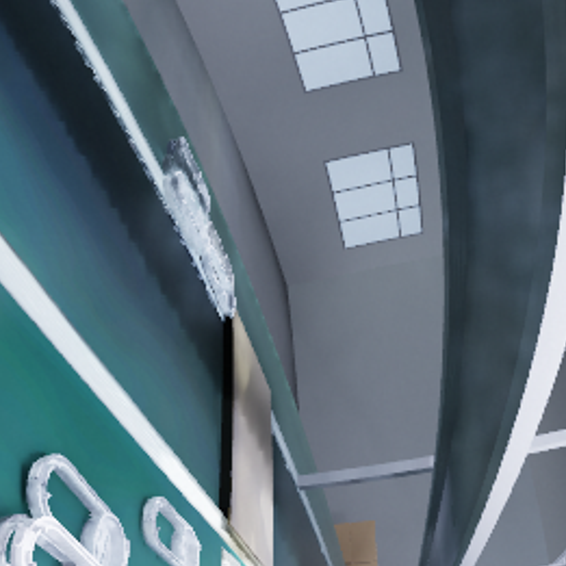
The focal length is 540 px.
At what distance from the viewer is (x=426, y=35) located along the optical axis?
709 millimetres

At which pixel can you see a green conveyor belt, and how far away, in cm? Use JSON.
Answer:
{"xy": [66, 198], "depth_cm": 54.9}

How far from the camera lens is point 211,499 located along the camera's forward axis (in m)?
0.82

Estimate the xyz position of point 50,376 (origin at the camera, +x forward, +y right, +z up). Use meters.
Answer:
(0.437, -0.201, -0.081)

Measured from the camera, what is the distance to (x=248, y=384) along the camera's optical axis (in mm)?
1141

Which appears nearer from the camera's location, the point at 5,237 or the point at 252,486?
the point at 5,237

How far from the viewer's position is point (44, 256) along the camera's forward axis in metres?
0.48

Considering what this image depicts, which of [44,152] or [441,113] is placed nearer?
[44,152]

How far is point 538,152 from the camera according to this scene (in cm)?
54.5

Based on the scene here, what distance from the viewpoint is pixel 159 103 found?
1.05 meters

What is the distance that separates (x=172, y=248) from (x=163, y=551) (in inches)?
19.87

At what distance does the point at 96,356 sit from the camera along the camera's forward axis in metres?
0.53

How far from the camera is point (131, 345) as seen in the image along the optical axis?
0.63m

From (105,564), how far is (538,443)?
5.366ft

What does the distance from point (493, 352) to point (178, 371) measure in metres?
0.55

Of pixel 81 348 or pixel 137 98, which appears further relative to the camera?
pixel 137 98

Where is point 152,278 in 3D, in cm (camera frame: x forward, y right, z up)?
(76.7, -18.7, 0.7)

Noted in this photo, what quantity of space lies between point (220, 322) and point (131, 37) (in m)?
0.60
